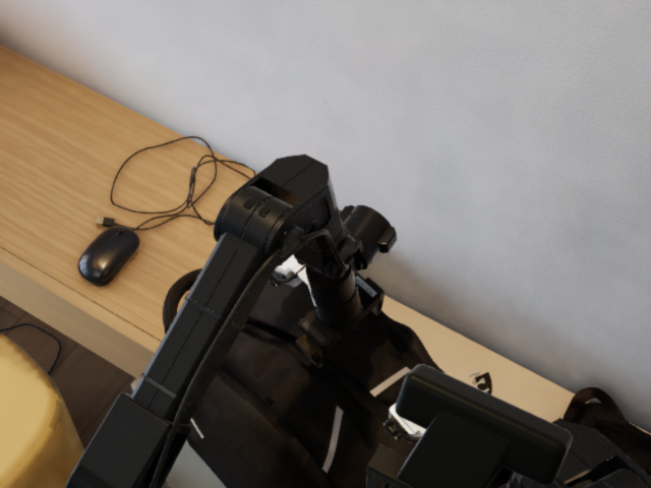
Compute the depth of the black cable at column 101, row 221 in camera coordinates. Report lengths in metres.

1.68

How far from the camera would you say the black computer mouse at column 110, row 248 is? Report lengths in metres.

1.62

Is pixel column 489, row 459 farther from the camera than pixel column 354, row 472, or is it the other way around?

pixel column 354, row 472

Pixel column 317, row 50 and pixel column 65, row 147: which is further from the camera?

pixel column 65, row 147

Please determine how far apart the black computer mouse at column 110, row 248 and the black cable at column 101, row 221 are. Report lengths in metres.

0.08

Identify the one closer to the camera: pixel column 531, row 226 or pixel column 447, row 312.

pixel column 531, row 226

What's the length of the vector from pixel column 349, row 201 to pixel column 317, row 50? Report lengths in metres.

0.30

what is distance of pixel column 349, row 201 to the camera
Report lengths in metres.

1.65

